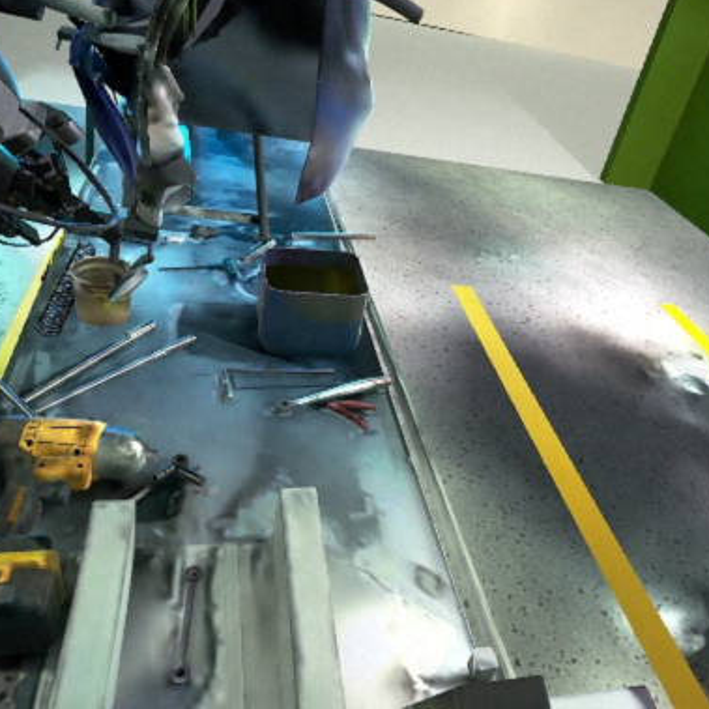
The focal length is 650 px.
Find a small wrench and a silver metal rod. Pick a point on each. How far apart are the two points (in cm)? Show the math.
Small wrench: pixel (195, 578), depth ≈ 69.2 cm
Silver metal rod: pixel (38, 412), depth ≈ 84.1 cm
Offset in the image plane ≈ 29.6 cm
Depth offset = 84.1 − 69.2 = 14.9 cm
Distance = √(offset in the image plane² + depth offset²) = √(29.6² + 14.9²) = 33.1 cm
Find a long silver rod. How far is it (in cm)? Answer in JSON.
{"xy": [85, 365], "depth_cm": 92.8}
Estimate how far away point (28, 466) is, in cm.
71.1
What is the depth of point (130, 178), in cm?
89.0
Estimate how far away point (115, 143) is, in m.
0.889
